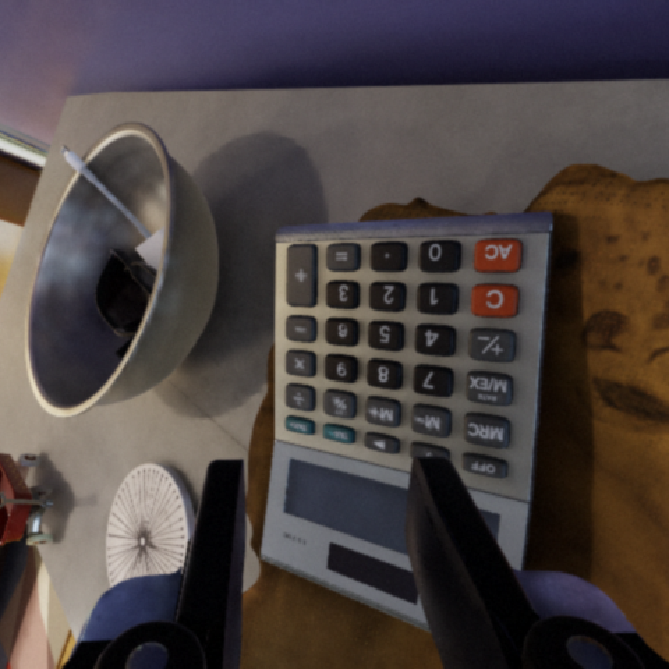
Query: Along the viewing direction, how far away is the red toy wagon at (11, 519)? Give it in centimeters. Format: JSON
Result: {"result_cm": 42.0}
Query: How far off is the white video adapter from the hand's fingertips? Give it in centimeters. Format: JSON
Result: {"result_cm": 32.1}
Query: is the red toy wagon left of the jaws
Format: JSON
Result: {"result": true}
Query: teleop check: sideways distance from claw to pixel (248, 329)? Give it in centimeters. Format: JSON Count right as positive.
Result: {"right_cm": -2.9}
Query: How far must I push the gripper forward so the fingertips line up with pixel (657, 466)? Give it in centimeters. Format: JSON
Result: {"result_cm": 4.0}
Query: how about the red toy wagon, up or down from the tool axis in the gripper cam? Format: JSON
Result: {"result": "down"}
Query: how far is the hand from pixel (219, 298) at the finger tips
Give it in centimeters. Format: JSON
Result: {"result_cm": 25.8}
